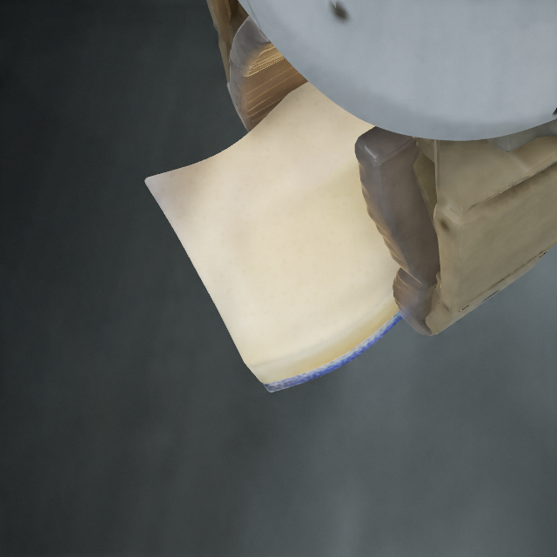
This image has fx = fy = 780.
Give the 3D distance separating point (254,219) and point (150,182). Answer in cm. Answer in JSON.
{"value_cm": 3.6}
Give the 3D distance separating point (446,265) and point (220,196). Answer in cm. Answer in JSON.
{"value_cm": 8.5}
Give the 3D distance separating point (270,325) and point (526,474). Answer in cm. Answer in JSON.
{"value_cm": 15.8}
